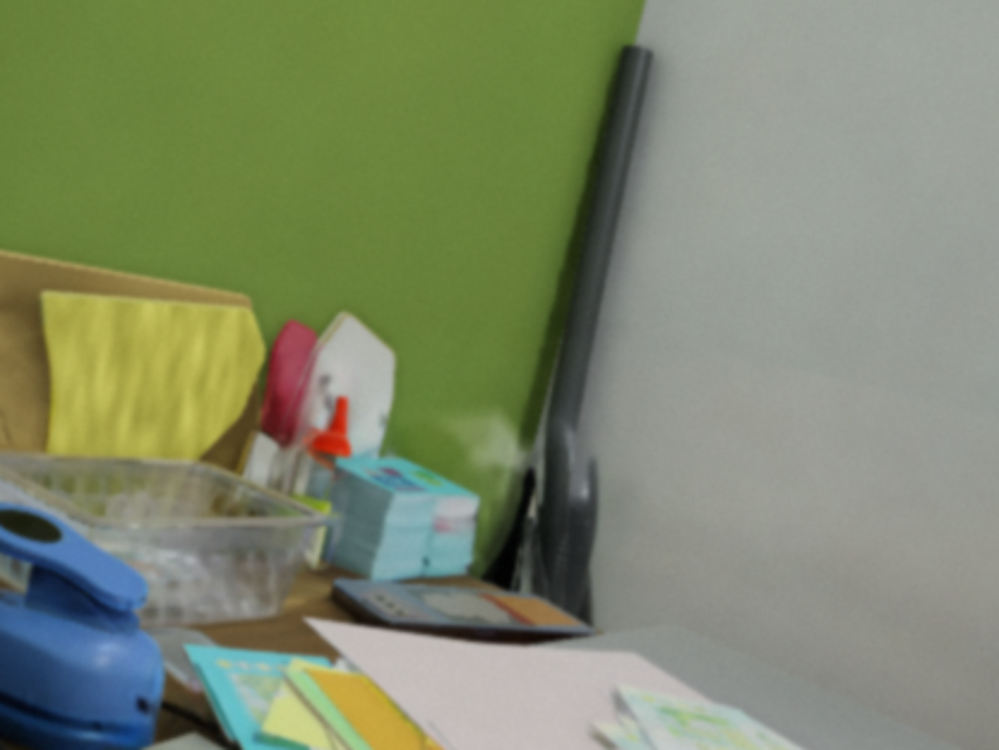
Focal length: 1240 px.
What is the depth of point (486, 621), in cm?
74.1
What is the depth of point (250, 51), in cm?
72.0
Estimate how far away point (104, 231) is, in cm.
67.1
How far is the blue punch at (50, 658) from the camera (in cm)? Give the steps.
Real size ≈ 8.1 cm
Edges: (28, 747), (81, 536)
Apparent size = √((81 − 28)² + (747 − 536)²) = 218 px
Depth = focal length × real size / apparent size = 1240 × 8.1 / 218 = 46.1 cm
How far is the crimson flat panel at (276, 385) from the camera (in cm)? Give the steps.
Real size ≈ 6.8 cm
Edges: (261, 422), (303, 324)
Apparent size = √((303 − 261)² + (422 − 324)²) = 107 px
Depth = focal length × real size / apparent size = 1240 × 6.8 / 107 = 78.8 cm
